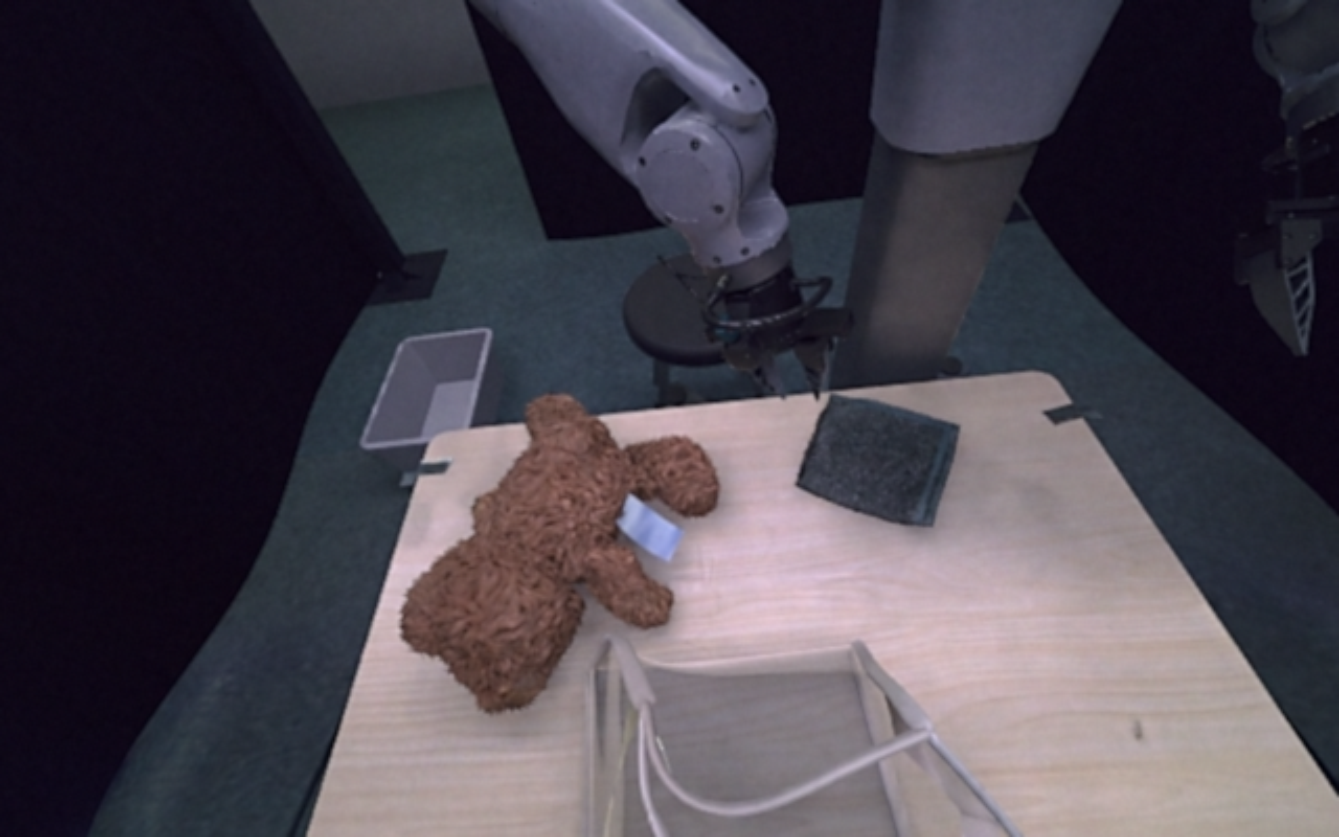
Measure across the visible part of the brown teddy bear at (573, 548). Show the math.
Actual size ≈ 28.5 cm
Endpoints: (475, 701), (644, 439)
Apparent size = √((644 − 475)² + (701 − 439)²) = 312 px
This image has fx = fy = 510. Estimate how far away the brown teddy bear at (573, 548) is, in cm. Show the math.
Depth = focal length × actual size / apparent size = 510 × 28.5 / 312 = 46.6 cm
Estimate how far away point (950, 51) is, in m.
0.39
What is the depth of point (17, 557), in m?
0.89
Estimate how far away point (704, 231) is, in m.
0.38
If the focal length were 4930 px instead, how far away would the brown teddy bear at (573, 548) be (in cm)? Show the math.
Depth = focal length × actual size / apparent size = 4930 × 28.5 / 312 = 450.3 cm
